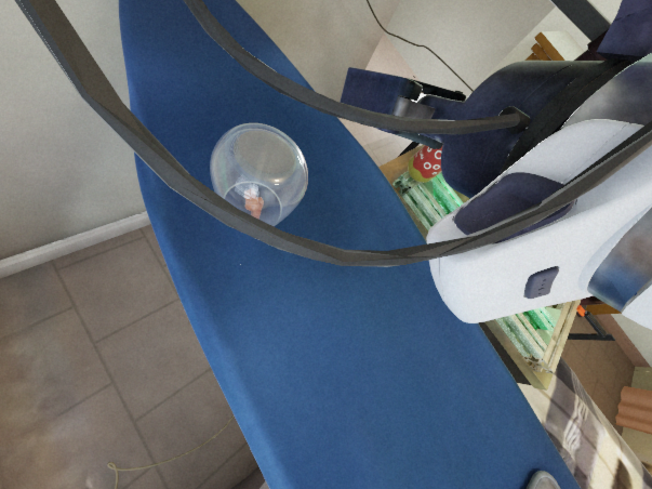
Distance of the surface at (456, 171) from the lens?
approx. 134 millimeters

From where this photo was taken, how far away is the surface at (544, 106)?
approx. 93 millimeters

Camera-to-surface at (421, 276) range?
approx. 356 millimeters

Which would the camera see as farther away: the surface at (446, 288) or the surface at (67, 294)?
the surface at (67, 294)

